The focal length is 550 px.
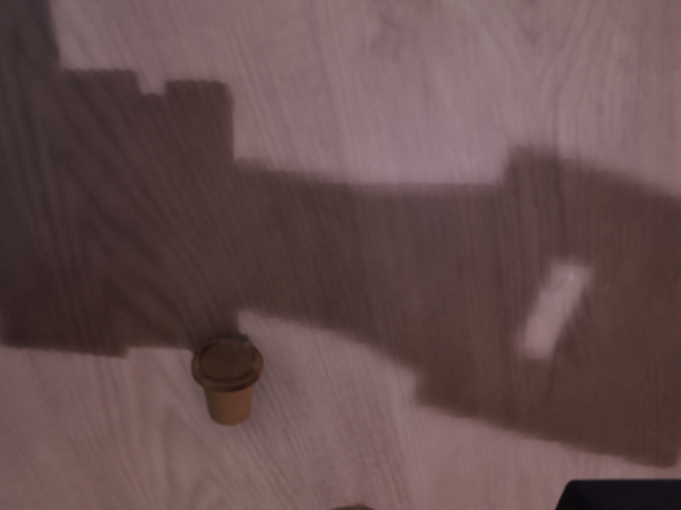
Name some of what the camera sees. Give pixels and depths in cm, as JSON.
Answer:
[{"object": "brown coffee capsule", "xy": [229, 363], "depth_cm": 22.4}]

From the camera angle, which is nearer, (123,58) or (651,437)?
(123,58)

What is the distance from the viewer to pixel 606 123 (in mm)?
234

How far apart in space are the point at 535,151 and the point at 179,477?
0.217m

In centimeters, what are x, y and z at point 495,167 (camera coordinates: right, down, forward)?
(5.9, -3.4, 23.4)

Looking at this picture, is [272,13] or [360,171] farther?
[360,171]

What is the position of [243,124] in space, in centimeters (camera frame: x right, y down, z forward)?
(-3.9, -5.0, 21.6)

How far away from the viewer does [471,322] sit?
25.2 centimetres

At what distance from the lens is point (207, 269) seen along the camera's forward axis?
9.08 inches

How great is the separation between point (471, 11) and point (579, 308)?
130 mm

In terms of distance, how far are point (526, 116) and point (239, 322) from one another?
5.55 inches

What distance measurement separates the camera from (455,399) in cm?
26.3

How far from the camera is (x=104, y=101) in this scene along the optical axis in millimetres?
207

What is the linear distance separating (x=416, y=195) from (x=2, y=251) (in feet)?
0.577

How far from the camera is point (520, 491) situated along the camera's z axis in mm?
282

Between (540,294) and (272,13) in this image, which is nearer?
(272,13)

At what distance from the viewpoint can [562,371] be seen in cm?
26.5

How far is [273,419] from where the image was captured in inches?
10.06
